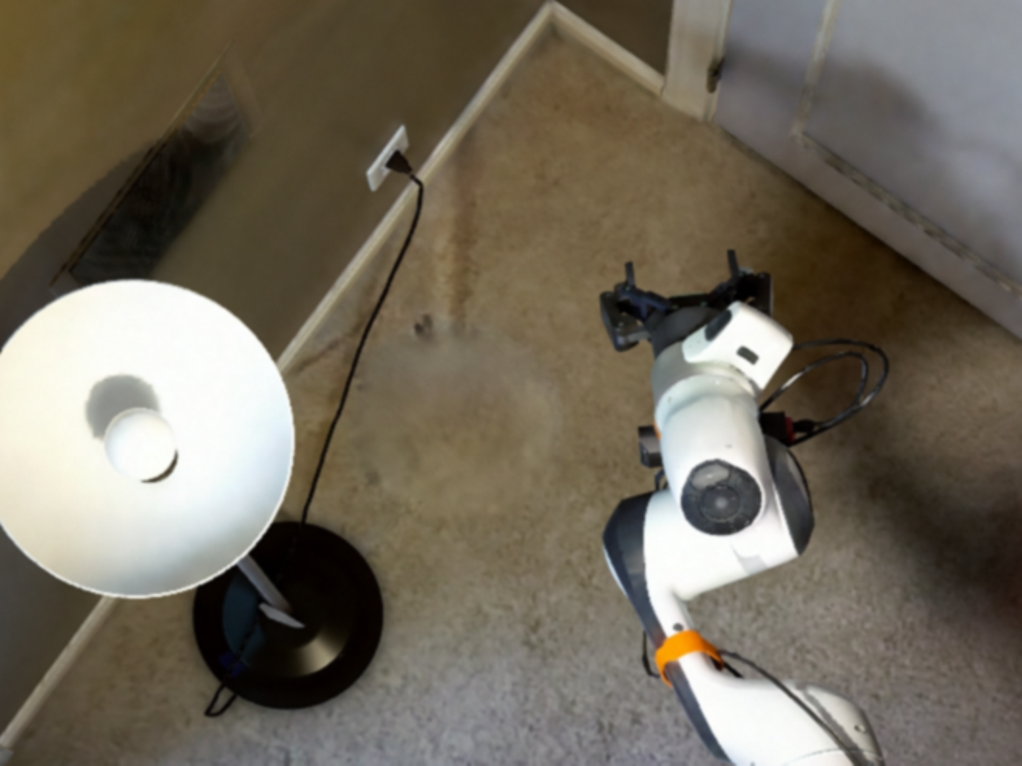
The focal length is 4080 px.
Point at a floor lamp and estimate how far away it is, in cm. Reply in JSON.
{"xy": [92, 438], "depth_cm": 325.0}
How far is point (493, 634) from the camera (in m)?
4.863
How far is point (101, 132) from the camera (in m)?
3.211
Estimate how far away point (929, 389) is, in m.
4.903
